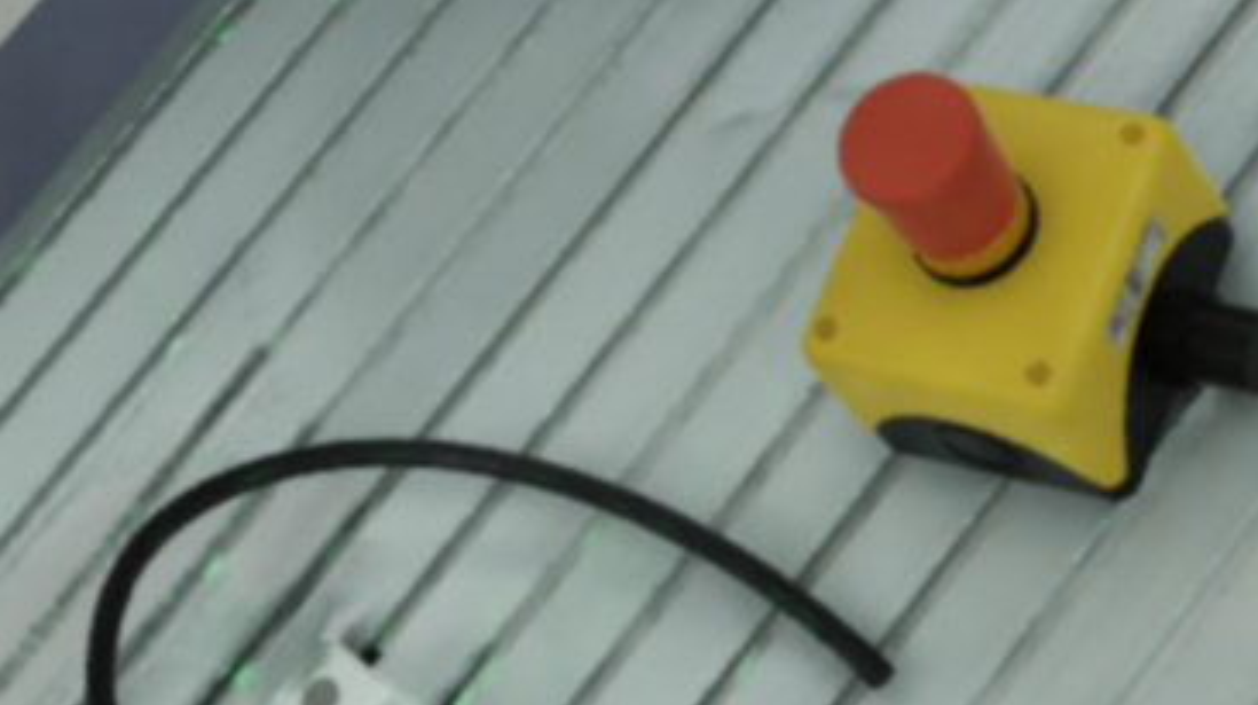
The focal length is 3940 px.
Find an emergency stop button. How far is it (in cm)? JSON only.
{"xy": [1005, 304], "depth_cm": 89.6}
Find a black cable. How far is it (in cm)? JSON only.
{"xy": [287, 462], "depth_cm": 96.8}
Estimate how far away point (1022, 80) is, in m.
1.00
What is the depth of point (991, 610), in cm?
92.7
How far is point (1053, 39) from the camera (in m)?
1.00
